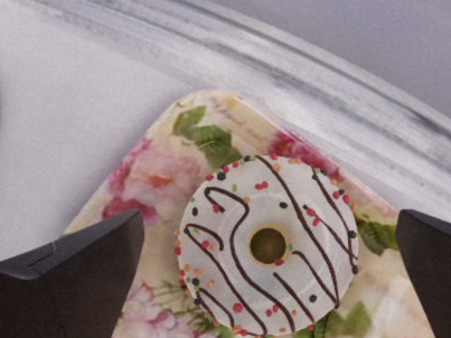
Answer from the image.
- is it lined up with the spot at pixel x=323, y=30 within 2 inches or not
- no
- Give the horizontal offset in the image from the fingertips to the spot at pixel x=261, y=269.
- 0.1 inches to the left
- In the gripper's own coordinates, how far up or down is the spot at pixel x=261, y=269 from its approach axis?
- 0.8 inches down
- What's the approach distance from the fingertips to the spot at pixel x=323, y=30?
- 5.3 inches
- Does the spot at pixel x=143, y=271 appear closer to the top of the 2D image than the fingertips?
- no
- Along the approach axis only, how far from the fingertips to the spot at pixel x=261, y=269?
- 0.2 inches
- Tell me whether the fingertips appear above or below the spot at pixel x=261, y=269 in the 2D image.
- above
